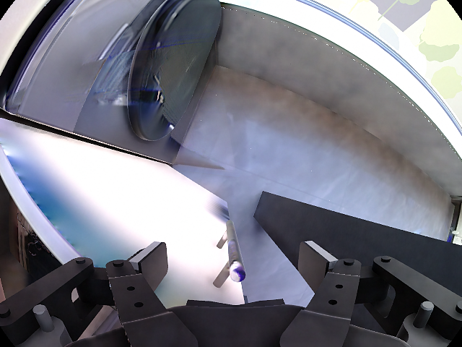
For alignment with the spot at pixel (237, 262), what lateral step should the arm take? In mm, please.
3 right

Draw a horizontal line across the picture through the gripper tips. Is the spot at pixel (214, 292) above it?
no

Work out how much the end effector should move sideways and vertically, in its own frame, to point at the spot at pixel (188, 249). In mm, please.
45 left; 21 down

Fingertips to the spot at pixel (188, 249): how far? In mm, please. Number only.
81

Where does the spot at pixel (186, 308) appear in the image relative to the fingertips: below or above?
below

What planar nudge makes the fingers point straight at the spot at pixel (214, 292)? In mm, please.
15 left; 39 down

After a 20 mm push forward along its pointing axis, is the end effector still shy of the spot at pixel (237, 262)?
no

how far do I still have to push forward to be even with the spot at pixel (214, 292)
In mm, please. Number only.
14

